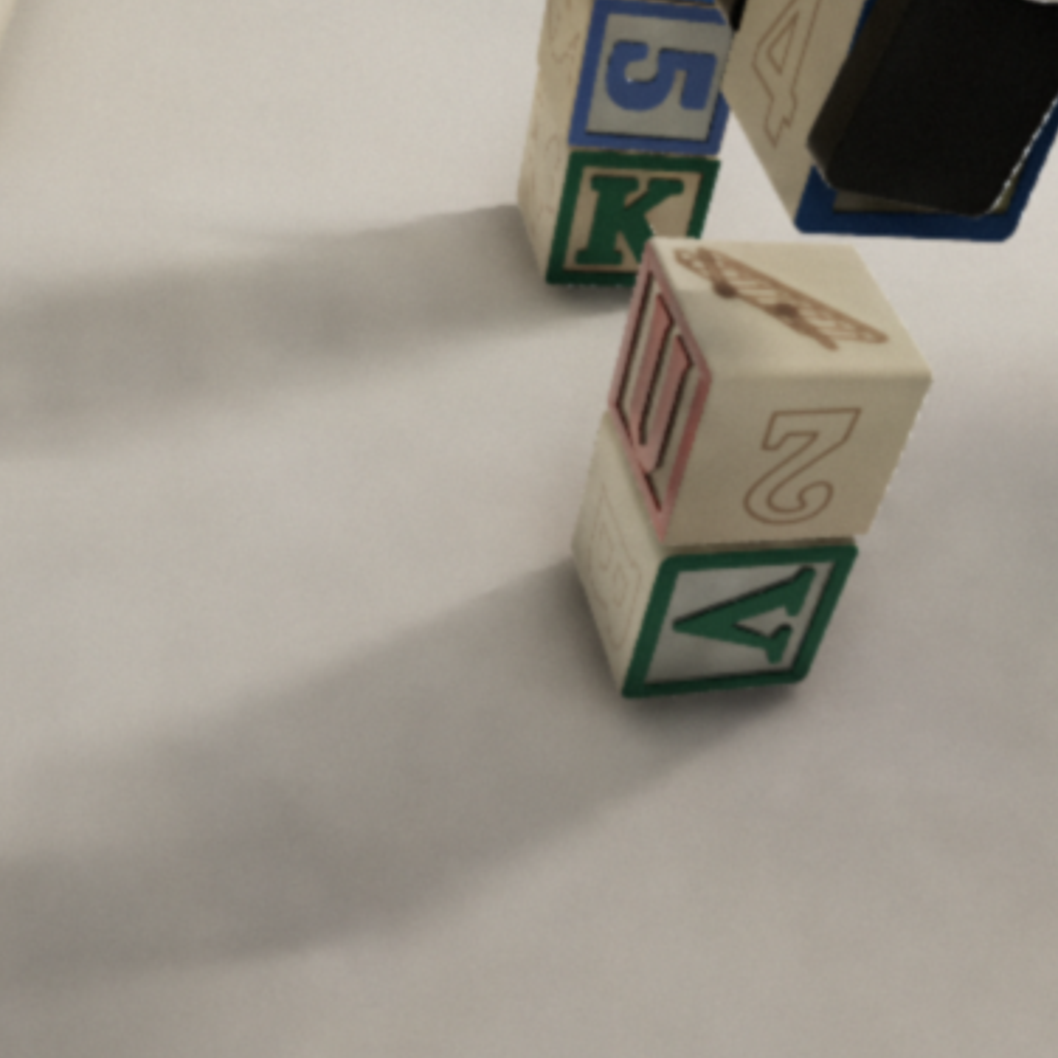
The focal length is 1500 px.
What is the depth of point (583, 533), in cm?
22.8
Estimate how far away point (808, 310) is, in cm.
19.3
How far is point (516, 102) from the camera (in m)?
0.340
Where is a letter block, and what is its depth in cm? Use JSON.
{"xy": [758, 370], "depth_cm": 18.1}
